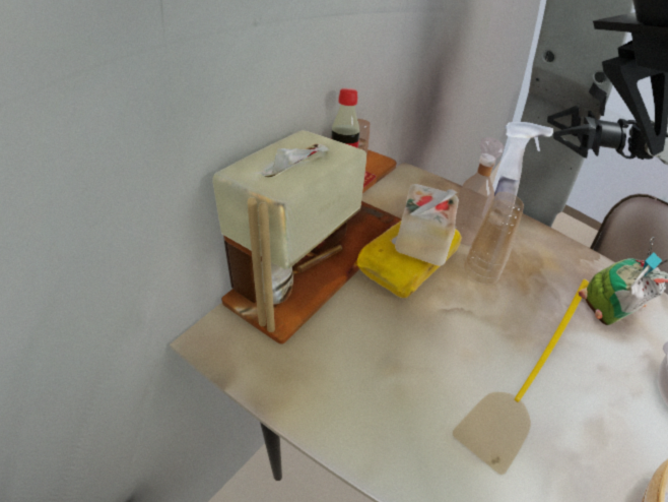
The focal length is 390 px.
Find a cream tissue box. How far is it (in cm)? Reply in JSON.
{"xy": [322, 194], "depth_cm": 49.8}
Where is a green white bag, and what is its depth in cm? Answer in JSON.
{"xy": [626, 290], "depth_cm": 56.6}
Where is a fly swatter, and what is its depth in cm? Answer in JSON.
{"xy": [505, 414], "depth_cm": 51.2}
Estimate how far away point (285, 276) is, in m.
0.61
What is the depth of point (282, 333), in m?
0.60
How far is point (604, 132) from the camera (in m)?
0.59
